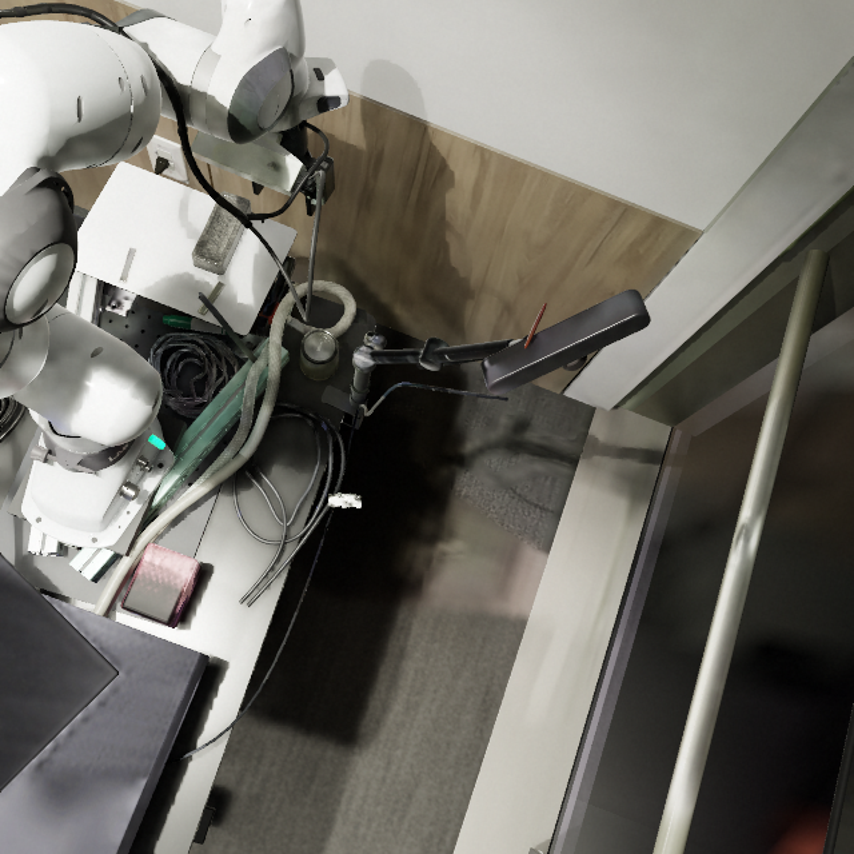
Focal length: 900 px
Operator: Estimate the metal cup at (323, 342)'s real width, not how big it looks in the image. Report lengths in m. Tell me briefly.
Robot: The real-world width of the metal cup at (323, 342) is close to 0.06 metres.
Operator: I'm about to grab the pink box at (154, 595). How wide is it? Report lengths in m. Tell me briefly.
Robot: To grasp the pink box at (154, 595), the gripper must open about 0.08 metres.
